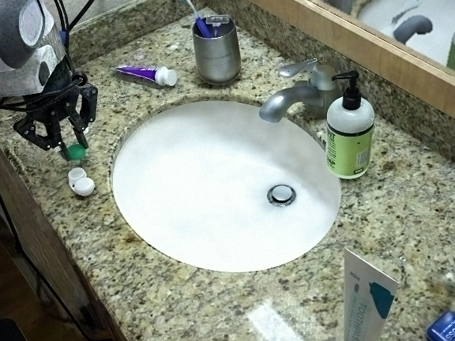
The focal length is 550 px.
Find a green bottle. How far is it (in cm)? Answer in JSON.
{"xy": [343, 133], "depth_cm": 78.8}
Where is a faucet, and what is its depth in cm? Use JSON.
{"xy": [318, 79], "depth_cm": 91.4}
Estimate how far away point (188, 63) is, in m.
1.121
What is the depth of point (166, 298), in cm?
74.8
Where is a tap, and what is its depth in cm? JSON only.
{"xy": [320, 105], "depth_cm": 94.4}
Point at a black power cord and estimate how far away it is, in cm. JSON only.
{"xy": [17, 243], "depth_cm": 123.1}
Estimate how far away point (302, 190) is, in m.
1.062
